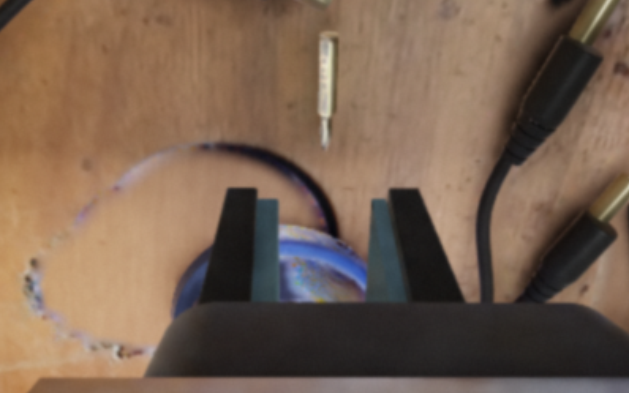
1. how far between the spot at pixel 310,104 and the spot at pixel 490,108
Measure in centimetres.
Just about 4.1 cm.
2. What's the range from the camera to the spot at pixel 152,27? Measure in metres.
0.174 m.
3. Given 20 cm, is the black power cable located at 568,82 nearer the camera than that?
yes
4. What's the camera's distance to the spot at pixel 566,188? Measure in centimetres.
It's 19.9 cm away.
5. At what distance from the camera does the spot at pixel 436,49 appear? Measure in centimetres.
It's 17.9 cm away.
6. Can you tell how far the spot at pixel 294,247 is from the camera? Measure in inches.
The depth is 7.7 in.
